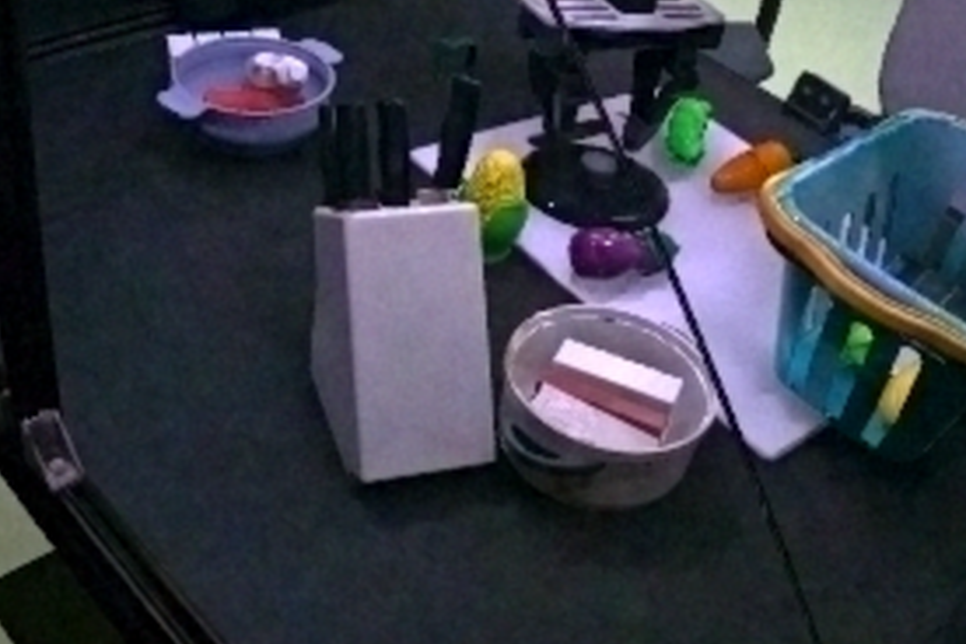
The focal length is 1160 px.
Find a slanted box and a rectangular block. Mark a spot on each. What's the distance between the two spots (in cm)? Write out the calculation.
Slanted box: pixel (372, 365), depth: about 57.1 cm
Rectangular block: pixel (572, 362), depth: about 64.2 cm
Offset across the image: about 10.6 cm
Depth offset = 64.2 - 57.1 = 7.1 cm
Total distance = sqrt(offset across the image^2 + depth offset^2) = sqrt(10.6^2 + 7.1^2) = 12.8 cm
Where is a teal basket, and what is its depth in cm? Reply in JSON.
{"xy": [894, 309], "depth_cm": 56.3}
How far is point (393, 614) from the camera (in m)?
0.547
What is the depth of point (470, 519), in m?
0.600
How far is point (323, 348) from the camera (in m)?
0.622
